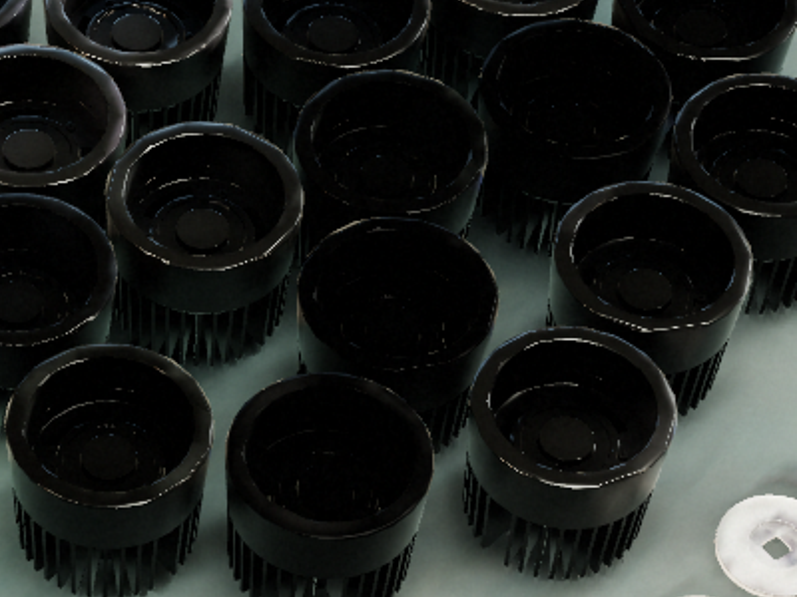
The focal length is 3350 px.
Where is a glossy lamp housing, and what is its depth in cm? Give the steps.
Position in the image: (536, 406)
Edges: (561, 564), (579, 326)
Apparent size = sqrt((579 - 561)^2 + (564 - 326)^2) = 239 px
Real size: about 7.0 cm
Depth = focal length * real size / apparent size = 3350 * 7.0 / 239 = 98.1 cm
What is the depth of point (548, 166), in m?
1.017
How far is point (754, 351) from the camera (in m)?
1.034
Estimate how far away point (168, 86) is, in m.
1.039
